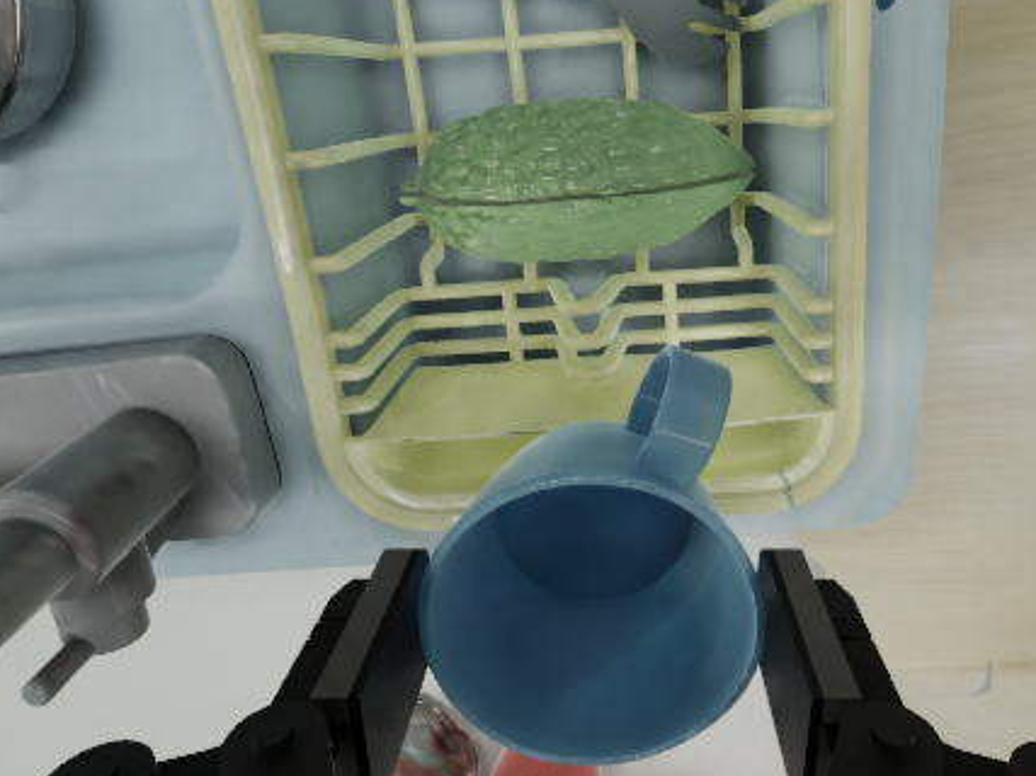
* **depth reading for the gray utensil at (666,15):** 22 cm.
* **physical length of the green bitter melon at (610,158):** 8 cm.
